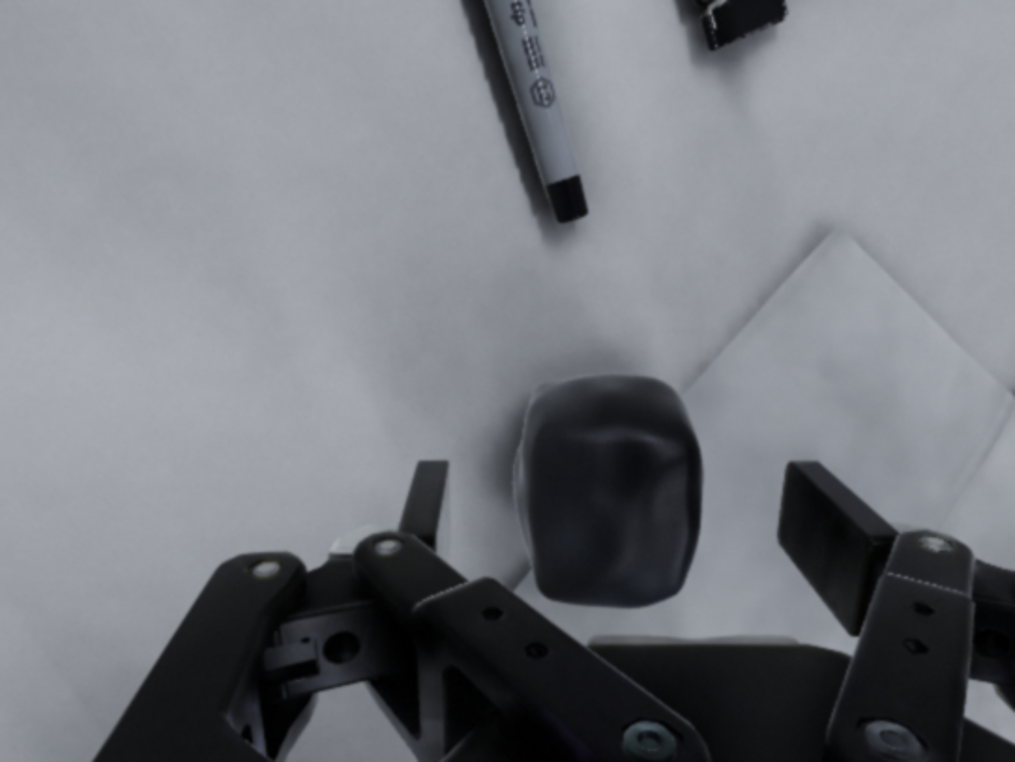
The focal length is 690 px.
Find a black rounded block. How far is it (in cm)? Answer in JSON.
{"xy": [618, 527], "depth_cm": 15.7}
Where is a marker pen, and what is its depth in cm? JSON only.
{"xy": [517, 36], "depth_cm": 16.5}
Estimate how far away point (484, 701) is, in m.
0.099
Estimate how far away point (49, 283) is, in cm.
18.8
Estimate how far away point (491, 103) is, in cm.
18.0
